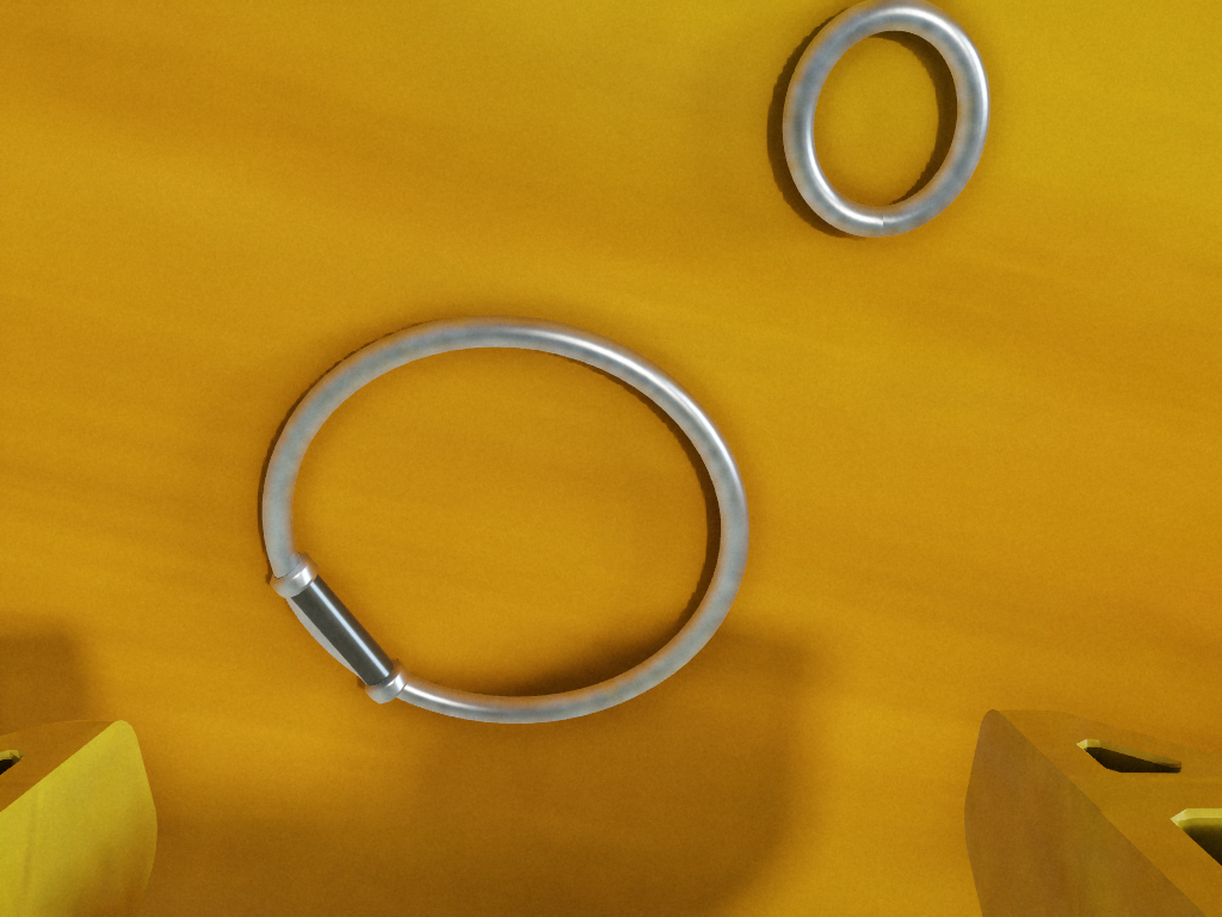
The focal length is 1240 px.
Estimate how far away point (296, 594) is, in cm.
13.3
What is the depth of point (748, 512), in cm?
12.9
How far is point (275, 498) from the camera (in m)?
0.13
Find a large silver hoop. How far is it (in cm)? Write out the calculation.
Position in the image: (285, 456)
Endpoints: (262, 518), (749, 518)
Size in pixels = 749 - 262 = 487 px
Real size ≈ 5.0 cm
Depth = focal length · real size / size in pixels = 1240 · 5.0 / 487 = 12.7 cm
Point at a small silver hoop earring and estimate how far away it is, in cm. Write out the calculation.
Position in the image: (924, 13)
Endpoints: (782, 118), (990, 118)
Size in pixels = 990 - 782 = 208 px
Real size ≈ 1.8 cm
Depth = focal length · real size / size in pixels = 1240 · 1.8 / 208 = 10.7 cm
